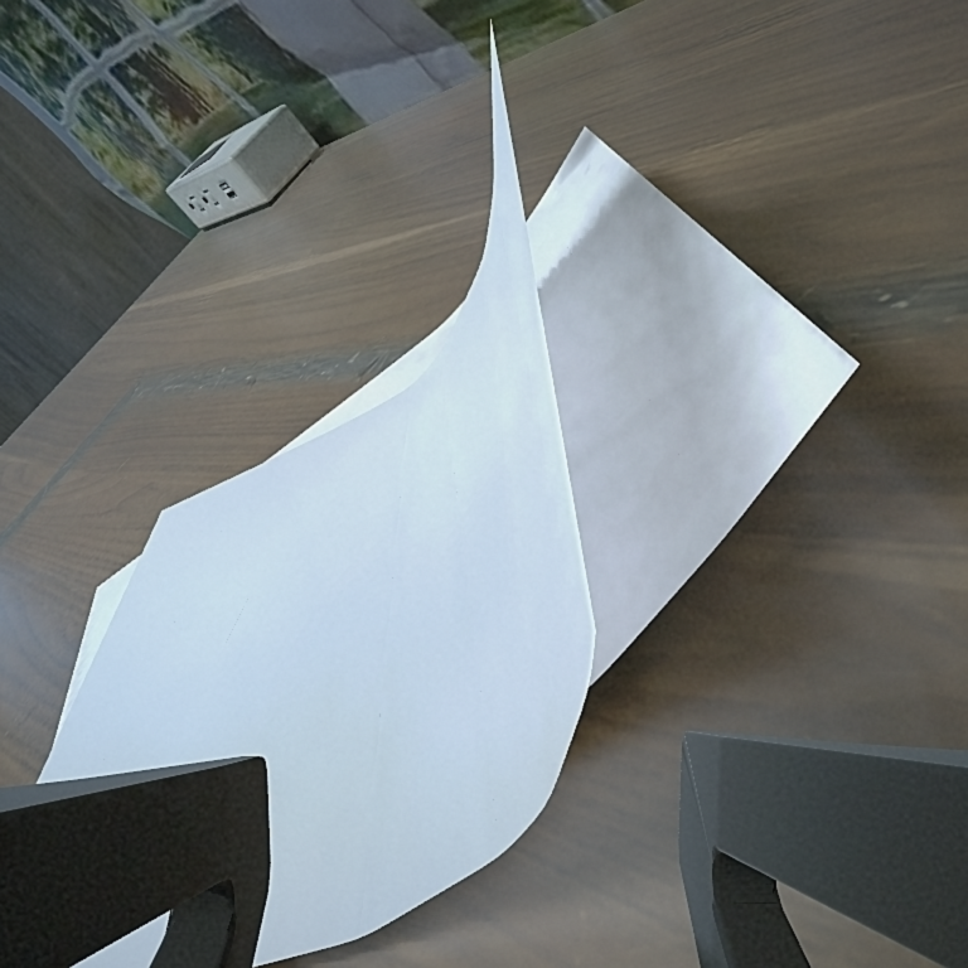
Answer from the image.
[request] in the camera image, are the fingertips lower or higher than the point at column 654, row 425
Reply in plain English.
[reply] In the camera image, the fingertips appear lower than the point at column 654, row 425.
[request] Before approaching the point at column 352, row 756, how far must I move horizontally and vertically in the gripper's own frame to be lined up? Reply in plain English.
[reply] The in-plane displacement from the gripper axis to the point at column 352, row 756 amounts to 3.2 cm to the left and 5.8 cm down.
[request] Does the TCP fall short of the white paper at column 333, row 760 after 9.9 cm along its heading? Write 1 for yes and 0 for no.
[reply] 1
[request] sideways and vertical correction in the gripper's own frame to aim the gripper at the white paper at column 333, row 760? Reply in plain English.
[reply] Aligning the claw with the white paper at column 333, row 760 in the gripper frame takes 3.7 cm to the left and 6.1 cm down.
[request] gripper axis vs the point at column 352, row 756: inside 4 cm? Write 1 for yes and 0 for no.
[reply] 0
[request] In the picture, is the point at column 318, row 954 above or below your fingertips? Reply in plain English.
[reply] The point at column 318, row 954 appears below the fingertips in the picture.
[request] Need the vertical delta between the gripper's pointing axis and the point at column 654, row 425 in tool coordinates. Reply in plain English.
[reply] Looking through the wrist camera, the vertical separation between the gripper's forward line and the point at column 654, row 425 is 2.6 cm up.
